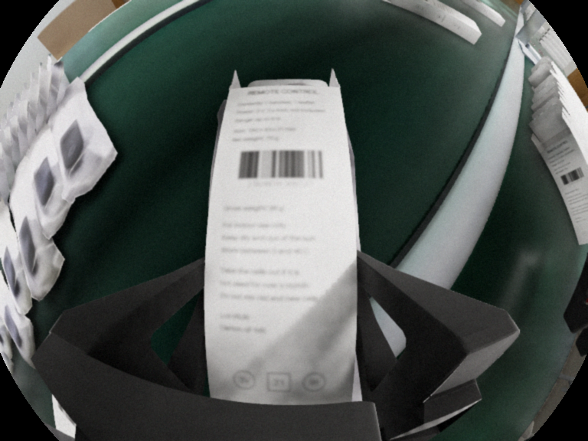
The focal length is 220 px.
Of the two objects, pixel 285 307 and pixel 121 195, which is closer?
pixel 285 307

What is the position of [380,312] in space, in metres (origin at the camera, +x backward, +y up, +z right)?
(-0.115, -0.054, 0.050)

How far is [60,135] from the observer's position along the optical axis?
136 millimetres

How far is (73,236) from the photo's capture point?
0.444ft

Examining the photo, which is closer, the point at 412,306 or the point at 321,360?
the point at 412,306

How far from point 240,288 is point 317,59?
8.03 inches

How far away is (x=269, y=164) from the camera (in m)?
0.092

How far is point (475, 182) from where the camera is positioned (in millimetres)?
132

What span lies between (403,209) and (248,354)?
0.129 m

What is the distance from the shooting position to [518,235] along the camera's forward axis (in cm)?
12.5

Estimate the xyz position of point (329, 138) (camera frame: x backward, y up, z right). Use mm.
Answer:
(-95, 37, 16)

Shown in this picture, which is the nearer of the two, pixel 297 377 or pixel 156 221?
pixel 297 377

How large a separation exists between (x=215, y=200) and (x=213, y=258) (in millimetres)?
24

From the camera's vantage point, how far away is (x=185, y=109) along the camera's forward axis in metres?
0.159

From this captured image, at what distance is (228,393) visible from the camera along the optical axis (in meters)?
0.070

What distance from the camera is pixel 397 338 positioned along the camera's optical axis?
0.111 m

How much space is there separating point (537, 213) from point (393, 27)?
0.280 meters
